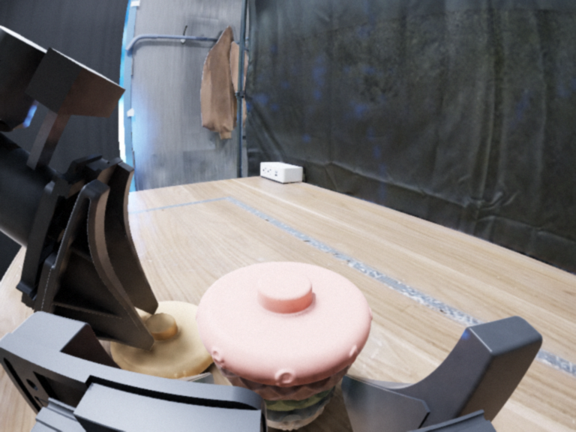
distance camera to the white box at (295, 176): 82.3 centimetres.
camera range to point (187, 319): 21.1 centimetres.
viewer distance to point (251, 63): 86.6 centimetres.
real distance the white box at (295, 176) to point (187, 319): 65.3 centimetres.
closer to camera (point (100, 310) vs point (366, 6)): Point (100, 310).
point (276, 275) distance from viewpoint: 13.2 centimetres.
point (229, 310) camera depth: 11.9 centimetres.
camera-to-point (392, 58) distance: 49.6 centimetres.
